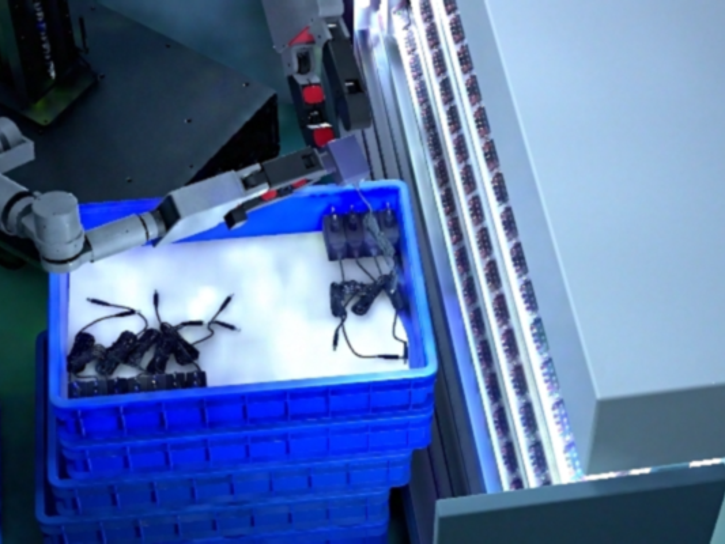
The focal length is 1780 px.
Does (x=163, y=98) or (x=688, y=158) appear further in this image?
(x=163, y=98)

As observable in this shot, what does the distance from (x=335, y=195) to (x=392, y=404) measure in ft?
1.35

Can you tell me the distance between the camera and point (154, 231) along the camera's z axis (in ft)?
8.78

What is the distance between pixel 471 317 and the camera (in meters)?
3.25

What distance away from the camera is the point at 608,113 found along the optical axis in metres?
1.78

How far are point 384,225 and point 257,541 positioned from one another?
0.64 metres

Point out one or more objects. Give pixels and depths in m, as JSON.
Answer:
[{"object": "adapter", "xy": [347, 170], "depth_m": 2.812}]

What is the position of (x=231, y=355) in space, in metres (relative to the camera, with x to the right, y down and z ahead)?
(-0.224, 0.144, 3.052)

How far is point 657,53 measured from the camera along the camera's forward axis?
1838 millimetres

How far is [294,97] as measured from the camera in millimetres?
2903

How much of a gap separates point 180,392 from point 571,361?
1.32 m

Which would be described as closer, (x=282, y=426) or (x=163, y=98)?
(x=282, y=426)

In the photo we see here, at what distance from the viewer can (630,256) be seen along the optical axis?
1.67 meters

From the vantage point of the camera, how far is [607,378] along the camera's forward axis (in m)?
1.58

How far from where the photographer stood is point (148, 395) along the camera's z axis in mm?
2872

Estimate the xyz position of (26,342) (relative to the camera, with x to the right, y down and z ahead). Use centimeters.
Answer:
(-69.1, 14.4, 365.5)

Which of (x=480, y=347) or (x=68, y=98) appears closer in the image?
(x=480, y=347)

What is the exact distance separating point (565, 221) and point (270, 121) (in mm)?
1936
